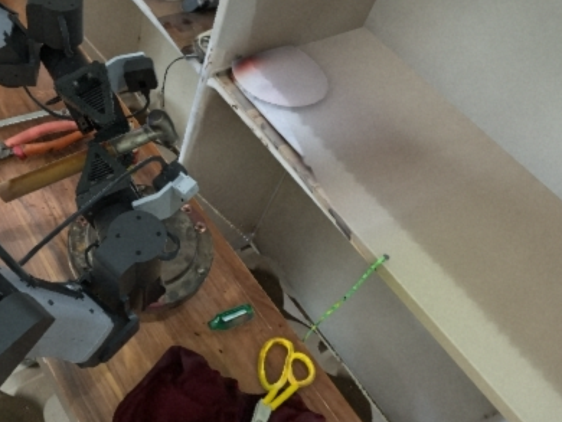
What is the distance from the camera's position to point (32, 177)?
2.049ft

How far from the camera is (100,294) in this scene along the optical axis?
0.545 metres

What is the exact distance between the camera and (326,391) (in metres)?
0.794

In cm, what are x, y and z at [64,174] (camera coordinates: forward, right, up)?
(63.7, -27.0, 4.5)

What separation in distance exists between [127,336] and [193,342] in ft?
0.787

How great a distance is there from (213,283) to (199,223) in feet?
0.324

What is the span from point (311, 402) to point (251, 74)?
0.476m

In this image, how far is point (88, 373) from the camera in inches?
27.14

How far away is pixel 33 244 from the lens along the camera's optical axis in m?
0.774

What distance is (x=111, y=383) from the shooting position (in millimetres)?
692

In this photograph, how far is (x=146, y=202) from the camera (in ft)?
1.944

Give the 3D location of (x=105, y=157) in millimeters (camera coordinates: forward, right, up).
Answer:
(623, -210, 64)

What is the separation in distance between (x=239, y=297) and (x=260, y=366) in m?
0.117

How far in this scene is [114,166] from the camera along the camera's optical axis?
1.993ft
